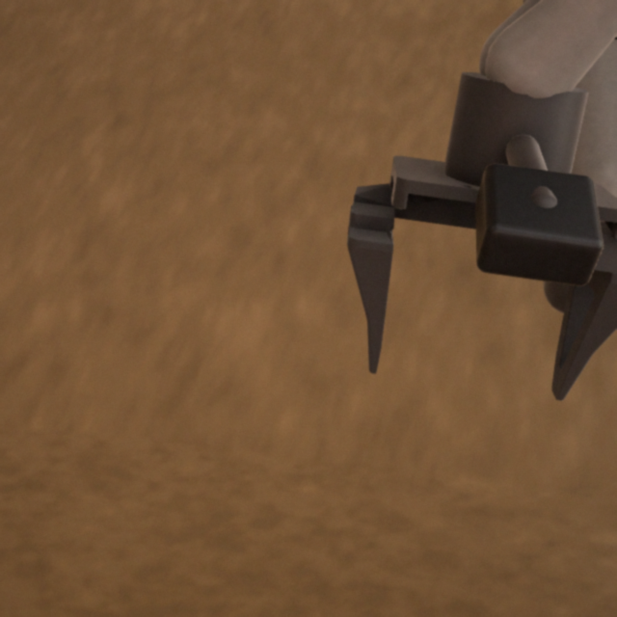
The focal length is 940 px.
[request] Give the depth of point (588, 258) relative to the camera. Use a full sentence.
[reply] In camera coordinates, point (588, 258) has a depth of 33.3 cm.
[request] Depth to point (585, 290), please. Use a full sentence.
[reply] As far as I can tell, point (585, 290) is 46.4 cm from the camera.
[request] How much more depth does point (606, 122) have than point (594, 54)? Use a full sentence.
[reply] Depth-wise, point (606, 122) exceeds point (594, 54) by 36.3 cm.
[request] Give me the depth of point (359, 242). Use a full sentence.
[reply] Measured from the camera, point (359, 242) is 41.2 cm away.
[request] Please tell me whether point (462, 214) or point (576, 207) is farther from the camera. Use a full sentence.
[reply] Between point (576, 207) and point (462, 214), the one that lies farther from the camera is point (462, 214).
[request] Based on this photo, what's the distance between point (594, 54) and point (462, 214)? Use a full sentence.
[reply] A string stretched from point (594, 54) to point (462, 214) would measure 10.0 cm.
